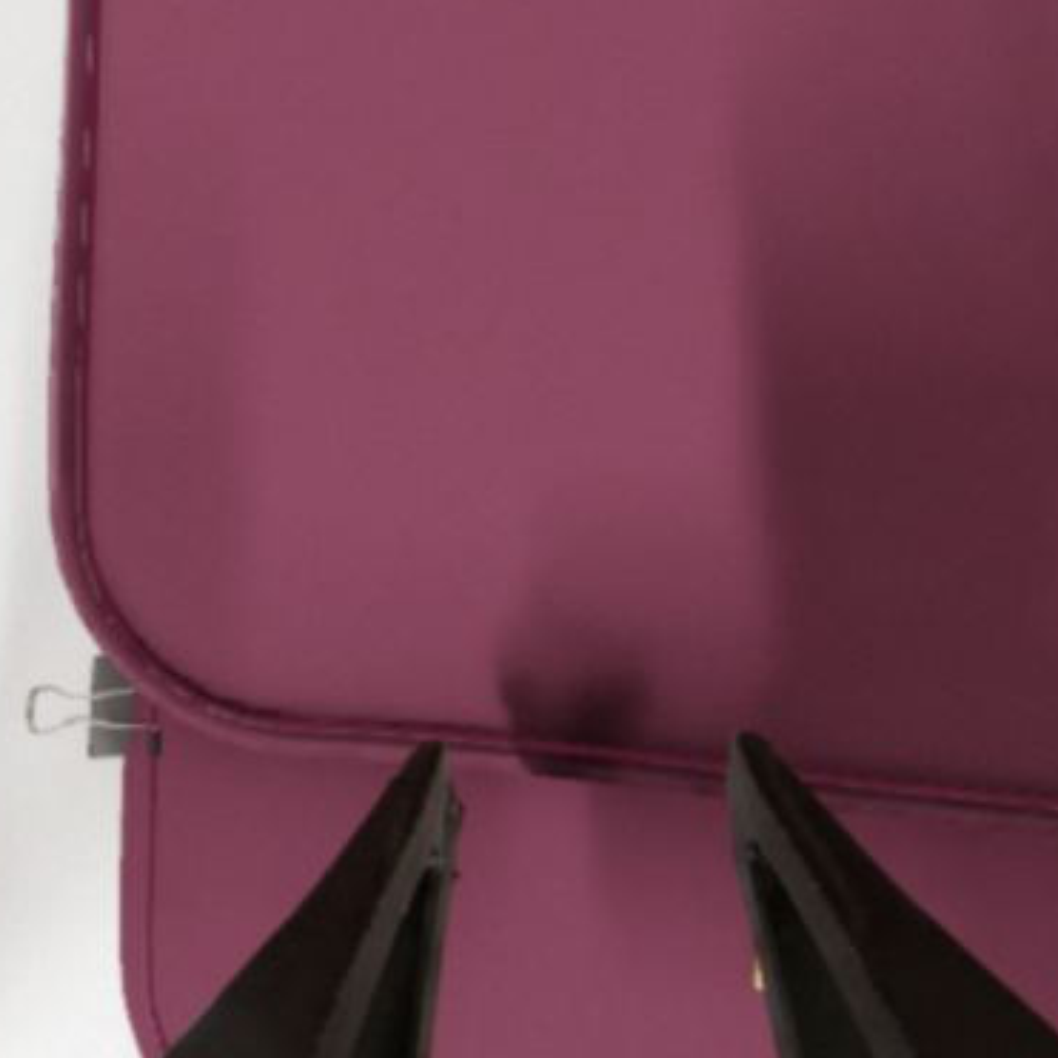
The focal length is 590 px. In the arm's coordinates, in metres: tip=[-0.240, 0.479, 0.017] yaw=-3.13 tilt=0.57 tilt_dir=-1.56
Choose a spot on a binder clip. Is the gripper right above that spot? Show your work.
Binder clip: at (109, 688)
Going straight down, the gripper lands at: (585, 715)
Error right in the image: about -0.118 m
Error up in the image: about 0.003 m
Image right, in the arm's axes = (cos(yaw), sin(yaw)) = (cos(-3.13), sin(-3.13)) = (-1.000, -0.012)
Image up, in the arm's axes = (-sin(yaw), cos(yaw)) = (0.012, -1.000)
Move = error right * image right + error up * image up = -0.118 * (-1.000, -0.012) + 0.003 * (0.012, -1.000) = (0.118, -0.002) m
Goal = tip + move = (-0.240, 0.479) + (0.118, -0.002) = (-0.122, 0.477) m
Distance to move = sqrt(0.118^2 + (-0.002)^2) = 0.118 m
Lined up (within 0.02 m)? 0.118 >= 0.02, so no
